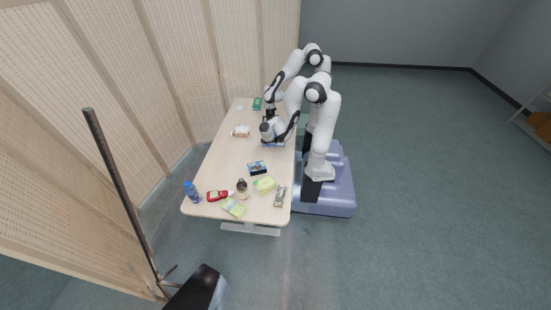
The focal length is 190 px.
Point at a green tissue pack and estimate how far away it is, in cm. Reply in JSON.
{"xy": [269, 185], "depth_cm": 127.7}
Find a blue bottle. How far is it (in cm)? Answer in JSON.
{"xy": [189, 191], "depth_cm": 115.8}
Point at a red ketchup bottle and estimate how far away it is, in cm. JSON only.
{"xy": [216, 196], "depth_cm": 125.4}
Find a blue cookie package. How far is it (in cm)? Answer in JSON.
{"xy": [256, 170], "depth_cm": 138.4}
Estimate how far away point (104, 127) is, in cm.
154.0
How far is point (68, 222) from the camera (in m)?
0.91
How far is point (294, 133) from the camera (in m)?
1.76
